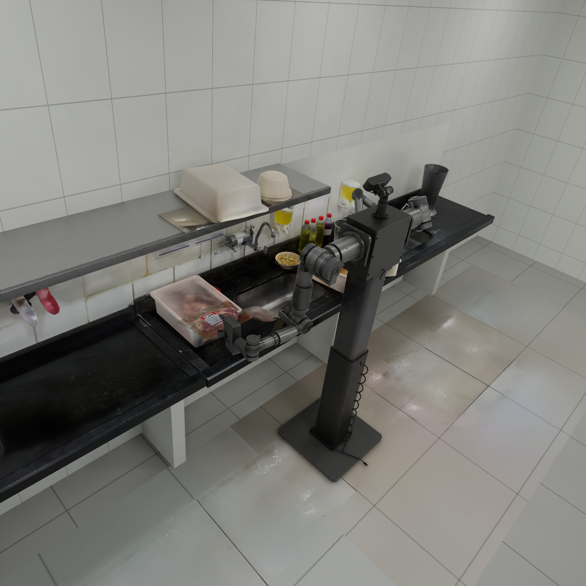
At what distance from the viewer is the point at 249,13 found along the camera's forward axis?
2.13m

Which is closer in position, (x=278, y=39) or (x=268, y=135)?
(x=278, y=39)

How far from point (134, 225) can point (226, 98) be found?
0.78 meters

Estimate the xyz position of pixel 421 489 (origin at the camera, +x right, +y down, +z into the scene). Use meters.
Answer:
(0.752, 1.147, 2.833)

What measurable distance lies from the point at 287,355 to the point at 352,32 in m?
2.18

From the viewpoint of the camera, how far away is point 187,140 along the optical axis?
2.22 m

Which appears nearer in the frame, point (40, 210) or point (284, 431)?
point (40, 210)

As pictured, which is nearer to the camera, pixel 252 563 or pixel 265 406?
pixel 252 563

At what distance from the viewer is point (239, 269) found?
2.87 metres

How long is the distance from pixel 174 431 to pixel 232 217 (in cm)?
124.7

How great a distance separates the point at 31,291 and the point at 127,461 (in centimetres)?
154.8

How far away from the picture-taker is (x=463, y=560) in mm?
2516

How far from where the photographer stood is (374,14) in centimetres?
269.8

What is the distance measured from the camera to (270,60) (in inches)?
91.94

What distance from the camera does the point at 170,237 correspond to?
190.1 centimetres

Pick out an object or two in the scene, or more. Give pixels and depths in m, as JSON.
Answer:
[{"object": "upturned tray", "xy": [212, 186], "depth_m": 2.048}, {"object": "upturned basins", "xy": [270, 187], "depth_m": 2.247}, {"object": "water filter", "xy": [229, 239], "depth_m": 2.644}, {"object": "pinkish-white plastic tub", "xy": [195, 294], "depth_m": 2.471}]

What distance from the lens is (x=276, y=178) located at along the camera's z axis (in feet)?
7.39

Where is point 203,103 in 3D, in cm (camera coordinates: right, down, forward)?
(-40.1, -85.2, 218.5)
